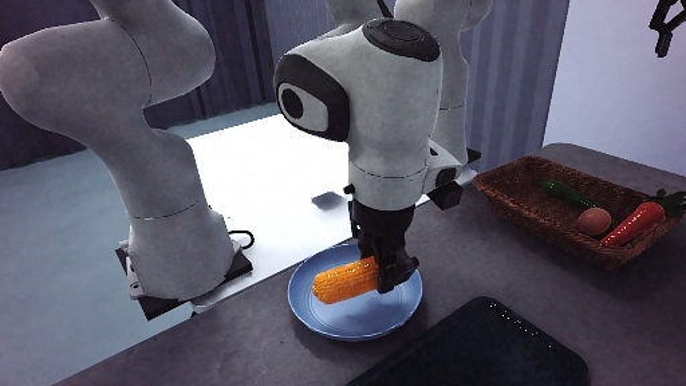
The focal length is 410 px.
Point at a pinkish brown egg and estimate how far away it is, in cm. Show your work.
Position in the image: (600, 217)
Edge pixels: (594, 208), (594, 234)
Size in the image = 234 - 208 = 26 px
Real size ~ 4.4 cm
Depth = focal length * real size / size in the image = 410 * 4.4 / 26 = 69.4 cm
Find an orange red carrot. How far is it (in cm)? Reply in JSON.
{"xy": [653, 208], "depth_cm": 64.5}
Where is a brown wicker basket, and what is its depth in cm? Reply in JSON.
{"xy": [521, 209], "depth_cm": 68.6}
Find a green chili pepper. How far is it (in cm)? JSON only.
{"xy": [572, 199], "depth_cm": 75.9}
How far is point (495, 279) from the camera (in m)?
0.64
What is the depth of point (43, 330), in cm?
162.9
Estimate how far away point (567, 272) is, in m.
0.64
